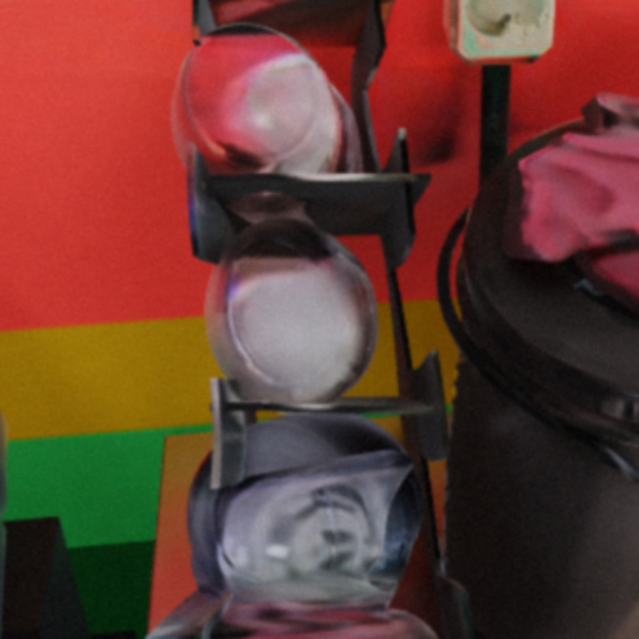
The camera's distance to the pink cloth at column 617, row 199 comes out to 57.4 centimeters.
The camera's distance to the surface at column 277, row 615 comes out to 57.6 centimeters.
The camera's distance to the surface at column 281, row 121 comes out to 53.9 centimeters.
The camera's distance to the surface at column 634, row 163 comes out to 58.5 centimeters.
